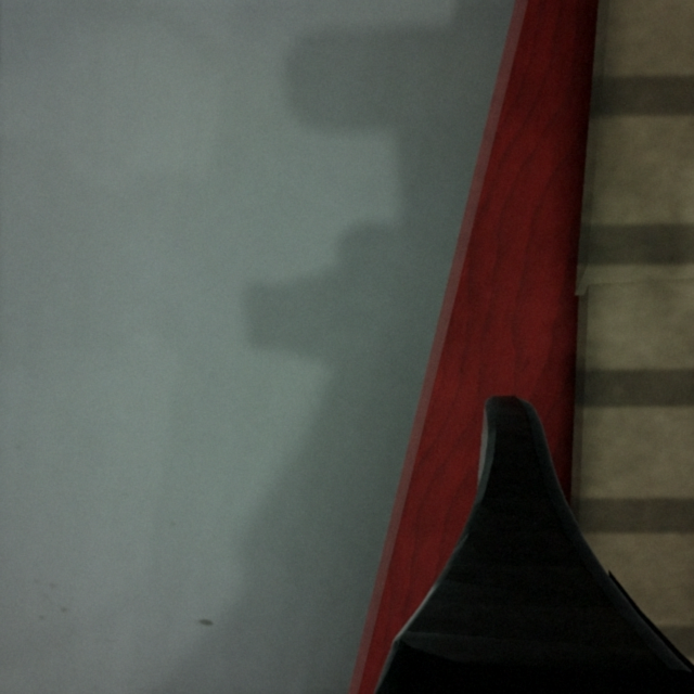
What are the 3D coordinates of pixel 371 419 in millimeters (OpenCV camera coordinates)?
(9, 26, 252)

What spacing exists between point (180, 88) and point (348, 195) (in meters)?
0.066

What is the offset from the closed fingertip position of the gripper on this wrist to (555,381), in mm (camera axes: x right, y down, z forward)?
(-4, -9, 22)

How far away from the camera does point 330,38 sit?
22.4 centimetres

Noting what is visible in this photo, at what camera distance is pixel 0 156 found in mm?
239

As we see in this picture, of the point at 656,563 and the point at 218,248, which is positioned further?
the point at 218,248

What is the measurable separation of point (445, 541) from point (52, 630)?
0.669ft

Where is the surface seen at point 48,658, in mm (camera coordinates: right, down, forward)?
(-122, 127, 283)

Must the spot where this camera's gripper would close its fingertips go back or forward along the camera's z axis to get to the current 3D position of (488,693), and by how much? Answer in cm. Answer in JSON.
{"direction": "back", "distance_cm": 7.2}

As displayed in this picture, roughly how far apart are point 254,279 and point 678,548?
15.7cm

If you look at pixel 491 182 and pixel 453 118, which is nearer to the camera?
pixel 491 182

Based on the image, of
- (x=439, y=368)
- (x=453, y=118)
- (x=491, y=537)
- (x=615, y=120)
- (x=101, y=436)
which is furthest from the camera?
(x=101, y=436)

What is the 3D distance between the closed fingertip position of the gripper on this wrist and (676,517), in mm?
33

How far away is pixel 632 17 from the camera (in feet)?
0.382

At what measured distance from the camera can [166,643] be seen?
0.912 ft

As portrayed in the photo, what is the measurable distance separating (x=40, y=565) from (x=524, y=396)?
21.8 cm

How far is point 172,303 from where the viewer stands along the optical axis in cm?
24.7

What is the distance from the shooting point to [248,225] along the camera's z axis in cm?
23.9

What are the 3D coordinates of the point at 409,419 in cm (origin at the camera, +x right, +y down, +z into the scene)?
(2.3, 2.6, 25.1)

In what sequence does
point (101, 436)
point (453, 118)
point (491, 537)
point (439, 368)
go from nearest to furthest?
1. point (491, 537)
2. point (439, 368)
3. point (453, 118)
4. point (101, 436)

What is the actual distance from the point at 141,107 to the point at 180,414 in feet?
0.354

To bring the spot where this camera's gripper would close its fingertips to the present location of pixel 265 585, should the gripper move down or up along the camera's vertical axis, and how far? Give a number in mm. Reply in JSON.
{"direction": "down", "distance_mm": 76}

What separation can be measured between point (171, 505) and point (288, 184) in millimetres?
128

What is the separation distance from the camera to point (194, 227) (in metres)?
0.240

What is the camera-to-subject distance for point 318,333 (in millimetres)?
246

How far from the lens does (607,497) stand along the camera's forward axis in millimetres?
138

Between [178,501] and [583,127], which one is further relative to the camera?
[178,501]
